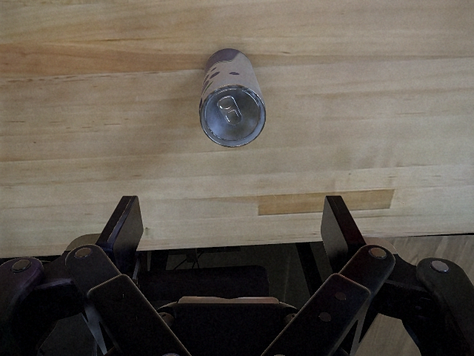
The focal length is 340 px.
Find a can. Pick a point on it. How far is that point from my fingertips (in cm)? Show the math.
Where the fingertips would meet: at (232, 198), depth ≈ 17.3 cm
Can: at (229, 107), depth ≈ 25.6 cm
Forward = object depth − fingertip depth = 25.6 − 17.3 = 8.3 cm
Right of the fingertips ≈ -0.3 cm
Down from the fingertips ≈ -6.3 cm
Total distance = √(forward² + right² + down²) = √(8.3² + (-0.3)² + (-6.3)²) = 10.4 cm
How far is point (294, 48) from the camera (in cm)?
36.4
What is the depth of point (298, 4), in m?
0.342
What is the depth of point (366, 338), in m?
0.661
